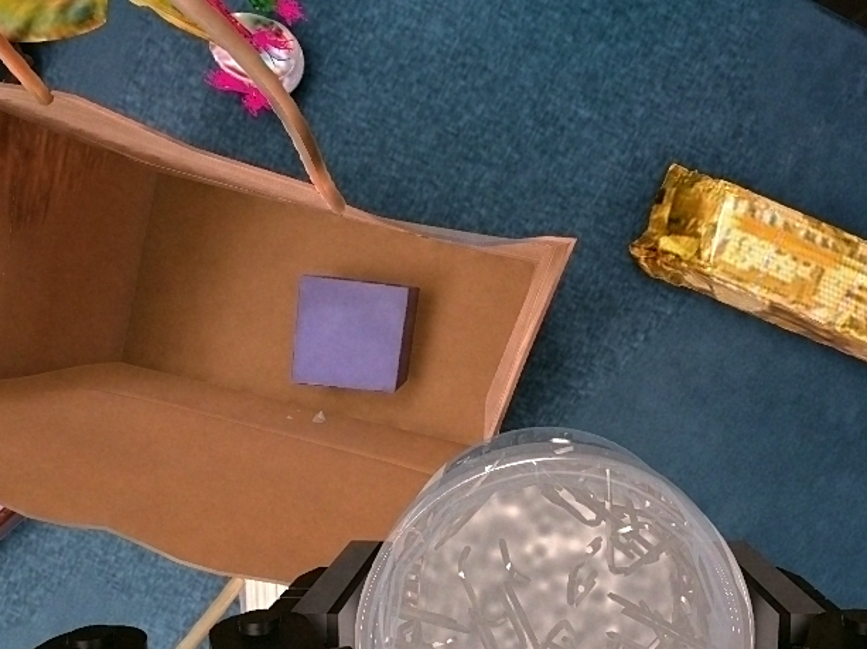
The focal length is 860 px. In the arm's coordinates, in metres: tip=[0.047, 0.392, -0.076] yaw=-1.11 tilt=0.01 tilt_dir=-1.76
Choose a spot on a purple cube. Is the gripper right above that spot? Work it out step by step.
Purple cube: at (338, 342)
Where the gripper would land: (544, 581)
Gap right in the picture ≈ -0.086 m
Gap up in the picture ≈ 0.027 m
Picture right, in the arm's axes = (cos(yaw), sin(yaw)) = (cos(-1.11), sin(-1.11)) = (0.445, -0.896)
Picture up, in the arm's axes = (-sin(yaw), cos(yaw)) = (0.896, 0.445)
Move = gap right × picture right + gap up × picture up = -0.086 × (0.445, -0.896) + 0.027 × (0.896, 0.445) = (-0.014, 0.089) m
Target = tip + move = (0.047, 0.392) + (-0.014, 0.089) = (0.033, 0.481) m
Distance to move = √((-0.014)² + 0.089²) = 0.090 m
Lined up (within 0.02 m)? 0.090 ≥ 0.02, so no
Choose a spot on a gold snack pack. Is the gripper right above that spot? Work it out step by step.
Gold snack pack: at (760, 256)
Where the gripper would land: (544, 581)
Gap right in the picture ≈ 0.116 m
Gap up in the picture ≈ 0.067 m
Picture right, in the arm's axes = (cos(yaw), sin(yaw)) = (cos(-1.11), sin(-1.11)) = (0.445, -0.896)
Picture up, in the arm's axes = (-sin(yaw), cos(yaw)) = (0.896, 0.445)
Move = gap right × picture right + gap up × picture up = 0.116 × (0.445, -0.896) + 0.067 × (0.896, 0.445) = (0.112, -0.074) m
Target = tip + move = (0.047, 0.392) + (0.112, -0.074) = (0.159, 0.318) m
Distance to move = √(0.112² + (-0.074)²) = 0.134 m
Lined up (within 0.02 m)? 0.134 ≥ 0.02, so no
